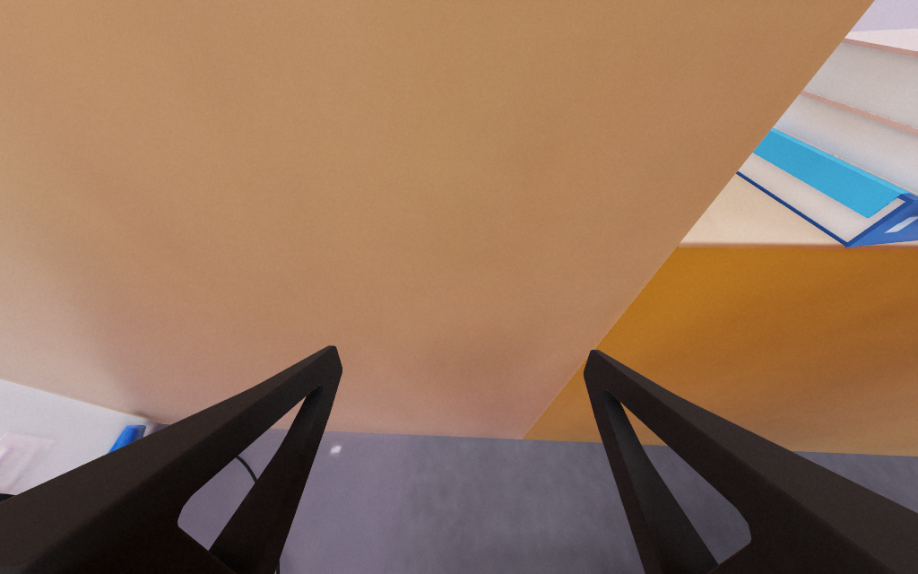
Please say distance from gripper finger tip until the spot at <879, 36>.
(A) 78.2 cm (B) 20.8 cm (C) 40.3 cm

(C)

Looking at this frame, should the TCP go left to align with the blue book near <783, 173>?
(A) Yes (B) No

(B)

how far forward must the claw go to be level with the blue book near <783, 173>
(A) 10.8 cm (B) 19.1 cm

(B)

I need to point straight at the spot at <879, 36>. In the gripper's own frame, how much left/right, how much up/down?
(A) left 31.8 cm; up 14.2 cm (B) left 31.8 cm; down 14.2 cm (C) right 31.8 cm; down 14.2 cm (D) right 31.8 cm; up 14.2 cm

(D)

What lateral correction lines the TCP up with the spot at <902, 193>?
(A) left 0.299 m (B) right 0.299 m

(B)

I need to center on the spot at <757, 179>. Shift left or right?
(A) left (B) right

(B)

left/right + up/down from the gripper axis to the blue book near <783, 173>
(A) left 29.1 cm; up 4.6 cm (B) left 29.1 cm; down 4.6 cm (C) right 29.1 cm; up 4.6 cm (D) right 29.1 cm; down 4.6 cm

(C)

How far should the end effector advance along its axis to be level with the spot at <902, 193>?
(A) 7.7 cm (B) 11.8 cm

(B)

